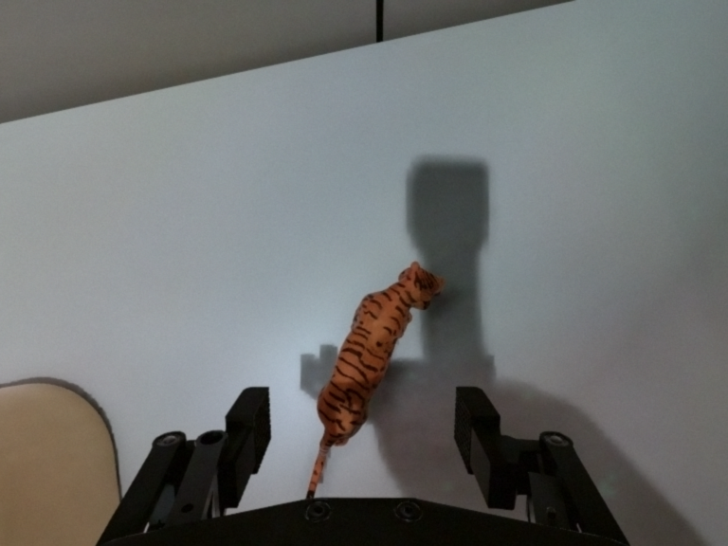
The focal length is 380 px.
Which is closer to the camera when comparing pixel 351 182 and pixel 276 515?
pixel 276 515

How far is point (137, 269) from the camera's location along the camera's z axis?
0.755 feet

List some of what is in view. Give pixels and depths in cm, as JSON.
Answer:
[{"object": "orange tiger toy", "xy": [386, 313], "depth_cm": 16.8}]

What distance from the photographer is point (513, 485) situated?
8.9 centimetres

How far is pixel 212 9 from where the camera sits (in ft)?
0.72

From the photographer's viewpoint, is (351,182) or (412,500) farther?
(351,182)

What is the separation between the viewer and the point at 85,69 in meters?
0.24

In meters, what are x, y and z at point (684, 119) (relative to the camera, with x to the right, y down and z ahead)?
(0.202, -0.096, 0.238)

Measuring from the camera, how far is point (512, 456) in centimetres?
9.1

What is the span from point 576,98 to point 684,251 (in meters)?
0.12

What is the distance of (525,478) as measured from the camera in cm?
9.5

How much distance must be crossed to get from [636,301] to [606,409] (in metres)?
0.06

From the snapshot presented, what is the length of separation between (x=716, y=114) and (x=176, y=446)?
1.103 feet

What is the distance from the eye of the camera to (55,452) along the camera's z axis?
178 millimetres

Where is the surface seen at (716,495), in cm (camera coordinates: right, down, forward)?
(18.4, 11.6, 19.7)

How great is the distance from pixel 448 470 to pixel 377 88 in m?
0.23

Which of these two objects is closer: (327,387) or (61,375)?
(327,387)

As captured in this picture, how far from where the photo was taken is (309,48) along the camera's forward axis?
260 millimetres
